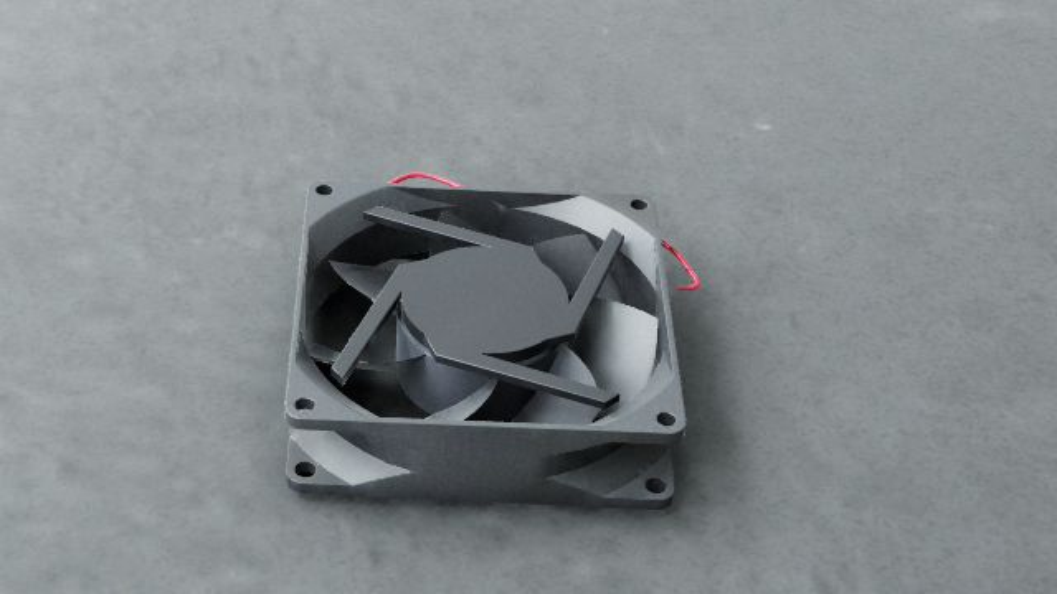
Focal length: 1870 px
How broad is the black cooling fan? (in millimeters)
97
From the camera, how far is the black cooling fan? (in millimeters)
436
